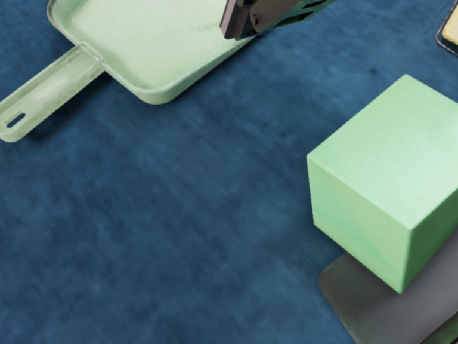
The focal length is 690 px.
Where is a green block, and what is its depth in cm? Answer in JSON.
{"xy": [402, 141], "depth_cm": 31.7}
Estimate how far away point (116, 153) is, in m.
0.42
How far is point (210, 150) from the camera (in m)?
0.41
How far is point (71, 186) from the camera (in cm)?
41.3
